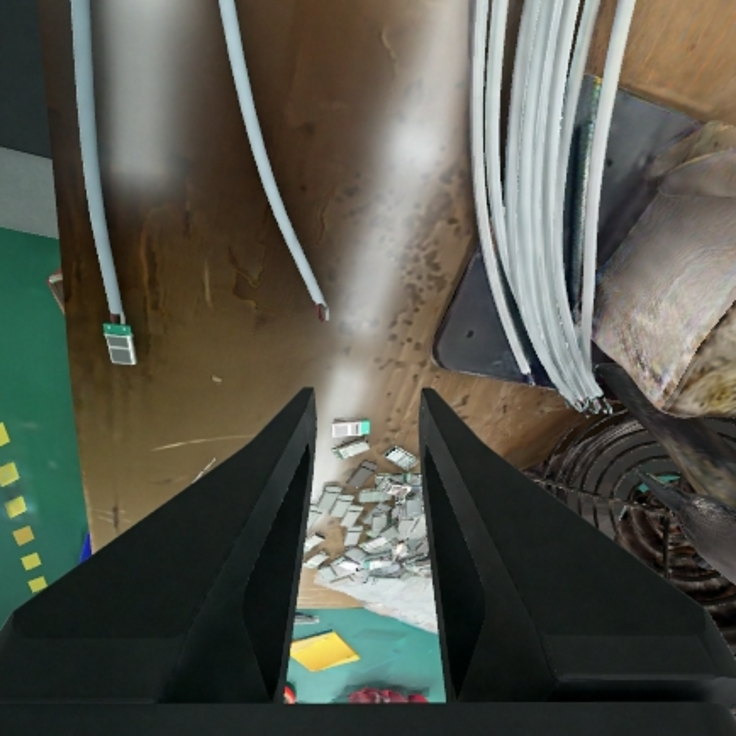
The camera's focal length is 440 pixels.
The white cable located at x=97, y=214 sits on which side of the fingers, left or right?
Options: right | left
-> left
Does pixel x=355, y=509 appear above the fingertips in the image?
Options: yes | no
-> no
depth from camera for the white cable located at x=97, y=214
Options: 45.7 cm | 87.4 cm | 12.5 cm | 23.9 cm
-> 12.5 cm
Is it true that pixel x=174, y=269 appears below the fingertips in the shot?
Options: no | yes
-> no
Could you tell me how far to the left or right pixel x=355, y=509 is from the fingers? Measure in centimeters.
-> Left by 0.8 cm.
